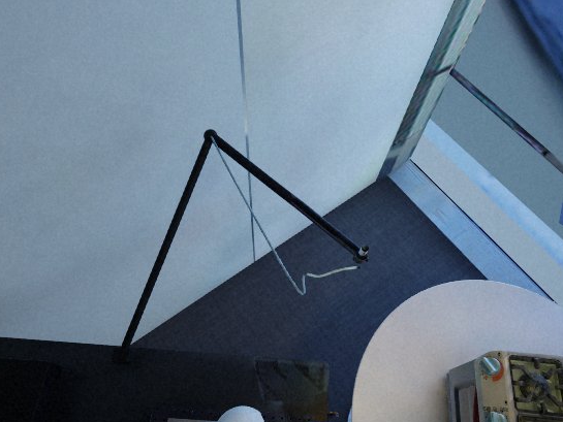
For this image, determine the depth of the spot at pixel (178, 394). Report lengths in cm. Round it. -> Maybe 127 cm.
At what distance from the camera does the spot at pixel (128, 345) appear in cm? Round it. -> Maybe 127 cm.
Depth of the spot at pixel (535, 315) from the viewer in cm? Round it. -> I'd say 144 cm.
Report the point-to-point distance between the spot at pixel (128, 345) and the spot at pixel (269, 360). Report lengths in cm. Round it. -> roughly 41 cm
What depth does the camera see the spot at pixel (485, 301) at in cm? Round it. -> Its depth is about 145 cm.
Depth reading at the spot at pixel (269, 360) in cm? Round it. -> Its depth is about 133 cm.
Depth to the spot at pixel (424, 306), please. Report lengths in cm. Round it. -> 144 cm or so.
